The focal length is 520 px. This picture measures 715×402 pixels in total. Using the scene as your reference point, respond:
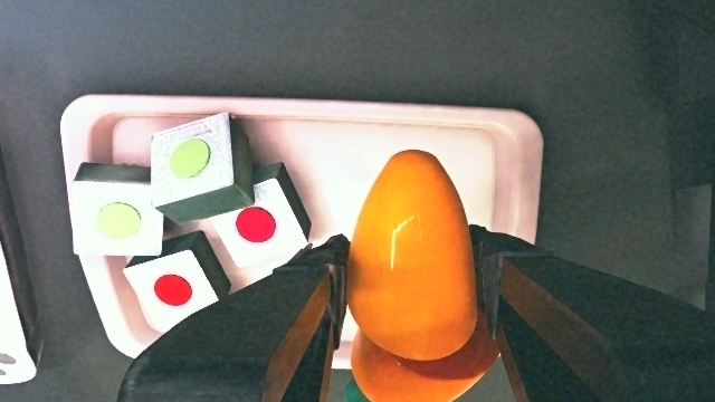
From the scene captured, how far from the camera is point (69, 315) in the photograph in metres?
0.291

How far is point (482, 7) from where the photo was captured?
0.714 ft

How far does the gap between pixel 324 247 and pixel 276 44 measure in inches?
4.85

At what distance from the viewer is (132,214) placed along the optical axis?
0.232 metres

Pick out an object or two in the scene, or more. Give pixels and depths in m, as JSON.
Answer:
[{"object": "sushi slice", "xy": [213, 171], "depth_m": 0.212}]

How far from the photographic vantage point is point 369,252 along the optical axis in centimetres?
12.0

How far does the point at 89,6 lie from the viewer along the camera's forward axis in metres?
0.220

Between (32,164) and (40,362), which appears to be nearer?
(32,164)

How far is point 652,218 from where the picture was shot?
25.9 centimetres

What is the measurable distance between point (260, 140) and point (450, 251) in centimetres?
14.7

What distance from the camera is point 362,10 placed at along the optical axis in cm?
21.9

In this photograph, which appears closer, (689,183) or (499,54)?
(499,54)

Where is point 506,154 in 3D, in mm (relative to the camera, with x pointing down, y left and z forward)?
(-21, -68, 237)

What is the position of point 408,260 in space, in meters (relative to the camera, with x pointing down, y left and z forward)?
(0.013, -0.011, 0.115)

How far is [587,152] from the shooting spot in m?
0.245

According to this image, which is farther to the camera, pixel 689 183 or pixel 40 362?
pixel 40 362

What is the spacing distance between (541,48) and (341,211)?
11.7 cm
